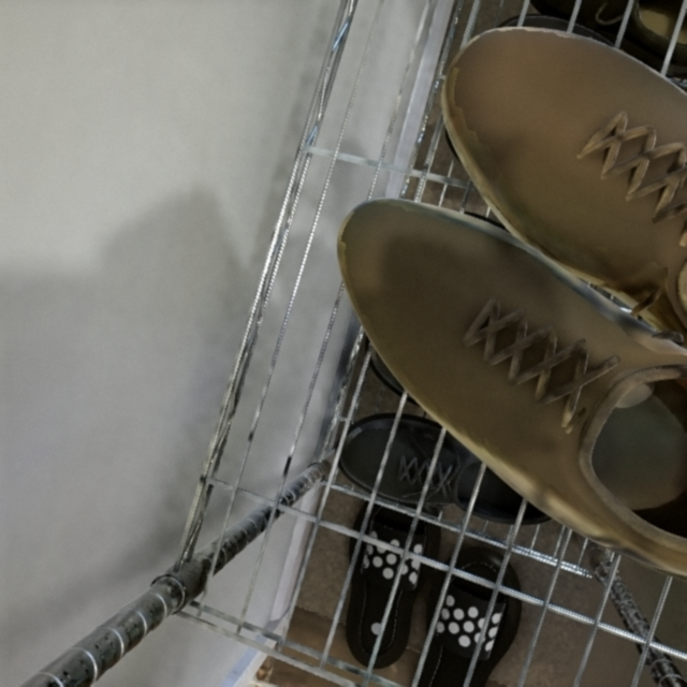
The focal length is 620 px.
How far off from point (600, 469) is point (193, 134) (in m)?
0.300

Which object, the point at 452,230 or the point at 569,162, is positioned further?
the point at 452,230

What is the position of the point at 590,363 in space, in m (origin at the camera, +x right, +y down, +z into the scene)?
(0.112, 0.009, 0.281)

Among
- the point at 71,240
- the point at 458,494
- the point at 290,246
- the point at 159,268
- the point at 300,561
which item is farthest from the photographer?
the point at 300,561

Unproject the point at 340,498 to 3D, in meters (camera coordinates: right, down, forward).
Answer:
(-0.004, 0.250, 0.995)

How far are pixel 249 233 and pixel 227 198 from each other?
5.6 centimetres

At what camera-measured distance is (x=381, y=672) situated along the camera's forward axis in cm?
98.5

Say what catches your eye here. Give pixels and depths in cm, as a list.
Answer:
- wire shelf [223, 547]: 49.6 cm
- brown shoe [605, 468]: 33.7 cm

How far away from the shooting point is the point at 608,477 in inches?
13.26

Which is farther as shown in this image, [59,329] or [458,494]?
[458,494]

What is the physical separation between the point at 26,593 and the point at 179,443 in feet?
0.502

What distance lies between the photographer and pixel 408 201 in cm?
35.4

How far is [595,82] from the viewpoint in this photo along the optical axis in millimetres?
310

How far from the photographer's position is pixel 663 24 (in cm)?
73.6

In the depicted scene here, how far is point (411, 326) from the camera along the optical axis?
13.10 inches

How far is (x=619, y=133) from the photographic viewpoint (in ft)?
0.954

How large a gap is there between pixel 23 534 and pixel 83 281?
0.428ft

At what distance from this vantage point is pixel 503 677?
93.9 centimetres
